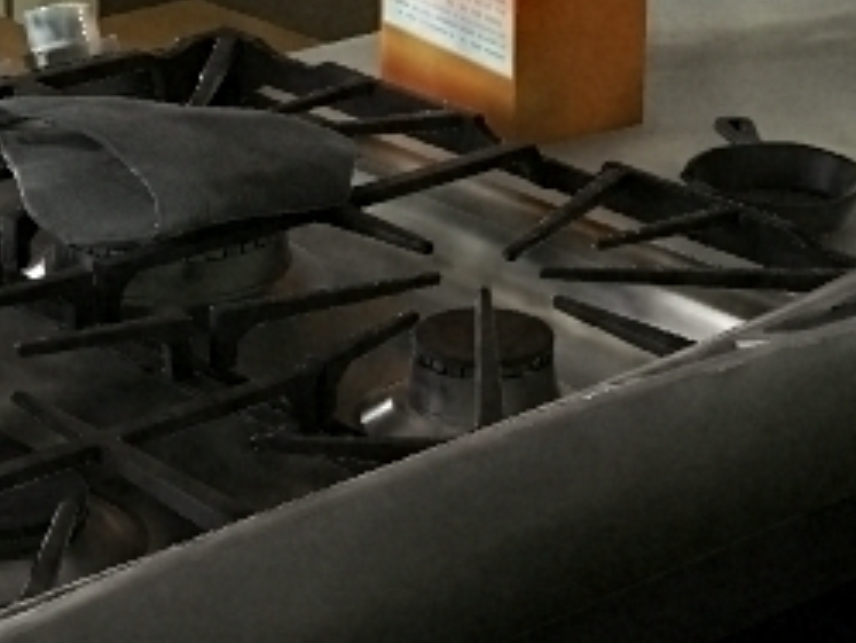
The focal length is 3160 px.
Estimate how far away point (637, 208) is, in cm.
154.3
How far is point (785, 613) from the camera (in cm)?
127.8
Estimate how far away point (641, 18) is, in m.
1.73
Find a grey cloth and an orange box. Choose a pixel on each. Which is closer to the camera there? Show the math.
Grey cloth: pixel (108, 166), depth ≈ 151.0 cm
Orange box: pixel (551, 29), depth ≈ 169.1 cm
Comparison: 151.0 < 169.1
Answer: grey cloth
